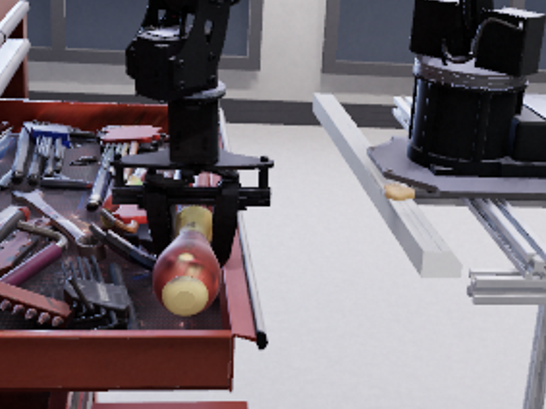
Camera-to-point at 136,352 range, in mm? The range from the camera to the point at 136,352 is 571 millimetres.
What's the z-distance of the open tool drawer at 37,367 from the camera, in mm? The image puts the open tool drawer at 37,367 at a depth of 568 millimetres.
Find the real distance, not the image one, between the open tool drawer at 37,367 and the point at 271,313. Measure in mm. Going straight from the open tool drawer at 37,367 to the point at 271,313 covers 1988 millimetres.
